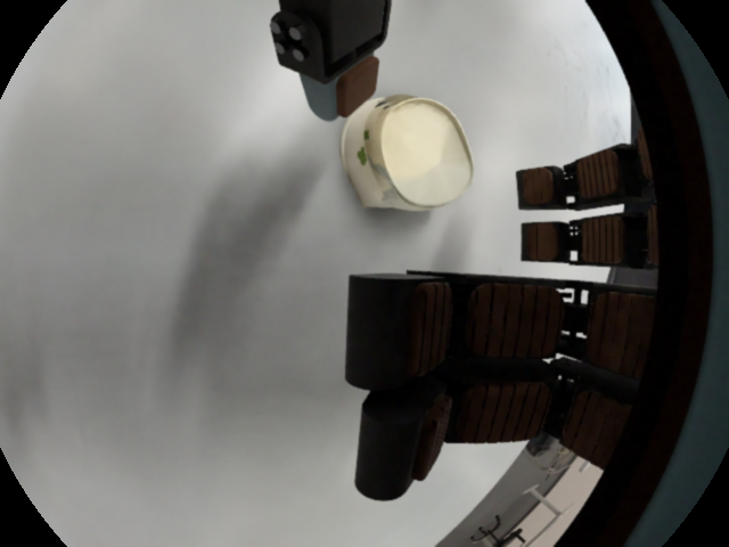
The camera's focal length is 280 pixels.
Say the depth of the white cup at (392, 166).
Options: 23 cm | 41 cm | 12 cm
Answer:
12 cm
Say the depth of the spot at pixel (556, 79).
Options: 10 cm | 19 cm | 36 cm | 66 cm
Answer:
19 cm
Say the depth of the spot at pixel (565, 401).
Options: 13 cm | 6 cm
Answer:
6 cm
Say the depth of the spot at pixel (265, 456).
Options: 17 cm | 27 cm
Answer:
17 cm
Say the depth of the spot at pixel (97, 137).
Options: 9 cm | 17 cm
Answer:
9 cm
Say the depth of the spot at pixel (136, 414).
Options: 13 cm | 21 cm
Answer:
13 cm
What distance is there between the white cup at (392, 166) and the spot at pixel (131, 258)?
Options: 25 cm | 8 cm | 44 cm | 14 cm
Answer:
14 cm
